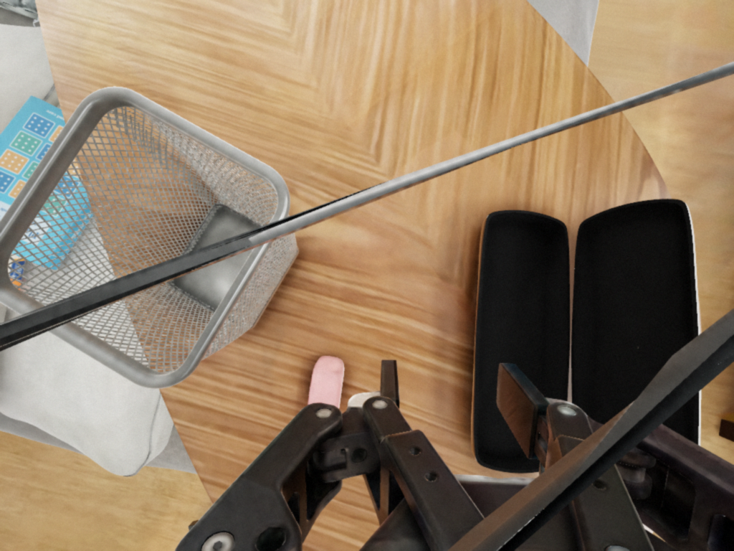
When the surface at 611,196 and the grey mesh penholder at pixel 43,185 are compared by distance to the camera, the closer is the grey mesh penholder at pixel 43,185.
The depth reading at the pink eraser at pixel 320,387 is 22 centimetres.
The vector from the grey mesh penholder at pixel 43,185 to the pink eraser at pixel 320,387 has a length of 17 centimetres.
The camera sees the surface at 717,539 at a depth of 9 centimetres.
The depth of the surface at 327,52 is 26 centimetres.
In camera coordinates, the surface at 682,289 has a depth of 18 centimetres.
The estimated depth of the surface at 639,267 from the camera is 20 centimetres.
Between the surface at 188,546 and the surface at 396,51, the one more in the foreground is the surface at 188,546.
